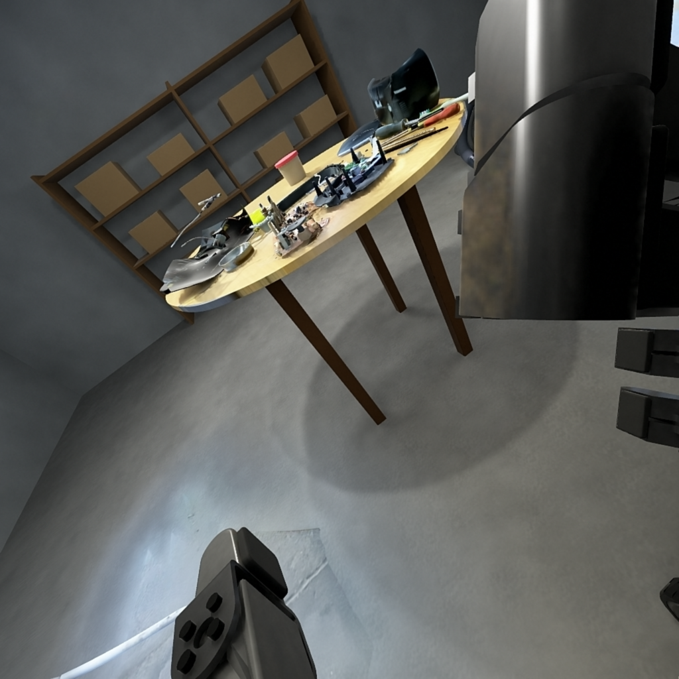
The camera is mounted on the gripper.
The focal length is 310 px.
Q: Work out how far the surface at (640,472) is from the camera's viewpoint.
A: 73.9 cm
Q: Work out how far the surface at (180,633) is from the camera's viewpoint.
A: 7.9 cm
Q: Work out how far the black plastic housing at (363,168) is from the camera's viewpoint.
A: 67.8 cm
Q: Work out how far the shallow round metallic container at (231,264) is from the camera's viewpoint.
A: 72.1 cm
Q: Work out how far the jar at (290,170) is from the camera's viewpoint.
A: 106.1 cm
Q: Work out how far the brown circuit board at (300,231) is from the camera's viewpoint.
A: 59.6 cm
